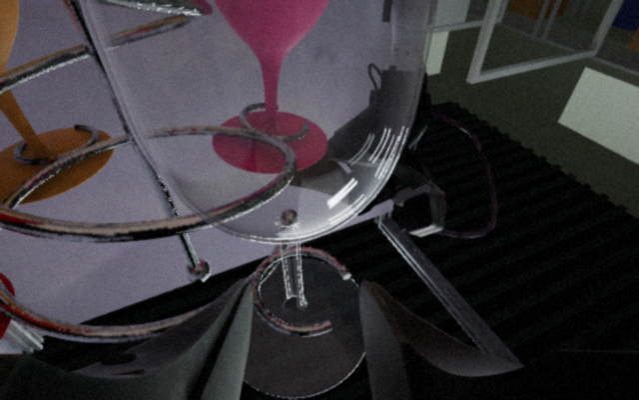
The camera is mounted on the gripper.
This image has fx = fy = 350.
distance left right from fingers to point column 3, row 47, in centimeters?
15.0 cm to the left.

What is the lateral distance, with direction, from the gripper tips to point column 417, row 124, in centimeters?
13.2 cm to the right.

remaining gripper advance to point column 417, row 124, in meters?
0.307 m.

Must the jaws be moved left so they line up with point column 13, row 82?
Yes.

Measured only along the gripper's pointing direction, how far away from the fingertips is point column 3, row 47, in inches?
3.8 in.

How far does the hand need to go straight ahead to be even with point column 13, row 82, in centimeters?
6.6 cm.

